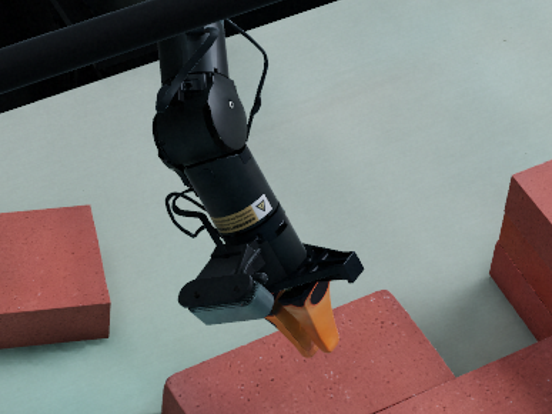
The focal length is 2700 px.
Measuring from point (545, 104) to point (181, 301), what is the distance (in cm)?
60.2

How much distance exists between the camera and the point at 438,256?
8.411 ft

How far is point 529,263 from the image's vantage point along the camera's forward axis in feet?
8.098

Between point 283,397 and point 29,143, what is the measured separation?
41.3cm

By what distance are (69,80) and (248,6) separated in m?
1.657

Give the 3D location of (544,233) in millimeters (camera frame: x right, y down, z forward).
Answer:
(241, 24, 2419)

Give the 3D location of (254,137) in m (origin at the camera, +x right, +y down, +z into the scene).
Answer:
(-0.021, -0.068, 2.645)

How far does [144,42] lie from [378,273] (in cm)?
116.9

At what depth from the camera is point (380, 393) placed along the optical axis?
239.0 centimetres

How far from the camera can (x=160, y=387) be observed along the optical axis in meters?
2.438

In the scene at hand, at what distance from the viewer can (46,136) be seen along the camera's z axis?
103.40 inches

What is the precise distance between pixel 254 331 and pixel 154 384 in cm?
11.2

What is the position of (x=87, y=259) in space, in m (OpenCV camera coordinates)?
(-0.172, 0.048, 2.464)

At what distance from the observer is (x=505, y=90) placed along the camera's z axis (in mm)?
2712

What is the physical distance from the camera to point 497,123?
8.799ft

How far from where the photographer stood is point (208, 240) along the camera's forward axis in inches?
100.60

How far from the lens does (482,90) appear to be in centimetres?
271.0
